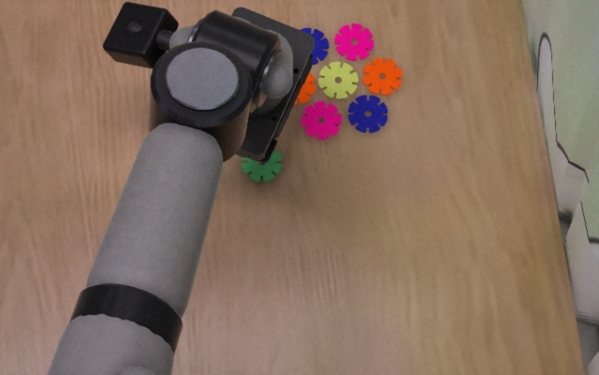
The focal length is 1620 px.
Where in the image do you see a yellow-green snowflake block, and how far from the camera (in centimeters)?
(354,77), 133.2 centimeters

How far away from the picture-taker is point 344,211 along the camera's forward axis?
51.11 inches

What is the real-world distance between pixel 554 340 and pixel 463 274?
0.09 metres

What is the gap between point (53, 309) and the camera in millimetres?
1264

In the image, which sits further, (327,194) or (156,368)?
(327,194)

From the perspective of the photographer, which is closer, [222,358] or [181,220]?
[181,220]

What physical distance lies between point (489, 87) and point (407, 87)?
67 millimetres

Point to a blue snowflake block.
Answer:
[376, 116]

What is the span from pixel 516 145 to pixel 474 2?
13.1 cm

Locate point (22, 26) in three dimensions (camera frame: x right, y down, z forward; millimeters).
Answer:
(-229, -133, 1338)

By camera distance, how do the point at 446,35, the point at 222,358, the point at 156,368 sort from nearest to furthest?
the point at 156,368 → the point at 222,358 → the point at 446,35

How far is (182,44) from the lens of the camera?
3.352 ft

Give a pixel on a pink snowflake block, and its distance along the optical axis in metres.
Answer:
(356, 52), 1.339 metres

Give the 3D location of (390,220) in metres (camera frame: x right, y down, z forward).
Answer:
(0.073, 0.027, 1.297)

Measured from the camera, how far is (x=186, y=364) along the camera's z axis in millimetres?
1254

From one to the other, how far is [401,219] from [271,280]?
0.379ft

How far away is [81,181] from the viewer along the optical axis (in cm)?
129.8

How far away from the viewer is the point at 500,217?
130.2cm

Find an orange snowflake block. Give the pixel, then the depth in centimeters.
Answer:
(386, 90), 132.9 centimeters

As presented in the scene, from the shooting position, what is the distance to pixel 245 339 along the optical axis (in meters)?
1.26

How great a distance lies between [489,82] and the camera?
52.68 inches
